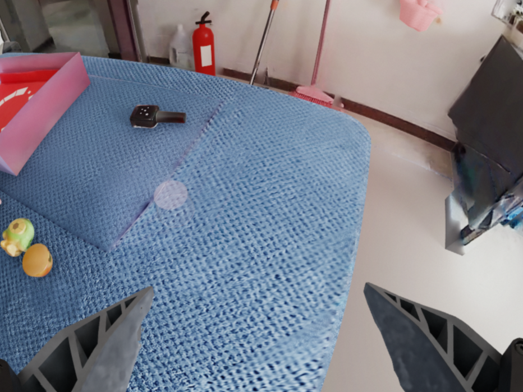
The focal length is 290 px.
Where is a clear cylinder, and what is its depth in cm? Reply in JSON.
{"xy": [172, 202], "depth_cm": 29.3}
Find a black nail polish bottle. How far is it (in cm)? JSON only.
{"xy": [142, 116], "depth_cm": 38.2}
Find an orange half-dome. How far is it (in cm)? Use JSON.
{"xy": [34, 267], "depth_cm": 26.5}
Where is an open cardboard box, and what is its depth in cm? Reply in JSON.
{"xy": [47, 98], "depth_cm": 37.1}
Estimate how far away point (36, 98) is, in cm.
34.9
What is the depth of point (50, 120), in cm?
39.3
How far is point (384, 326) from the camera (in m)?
0.089
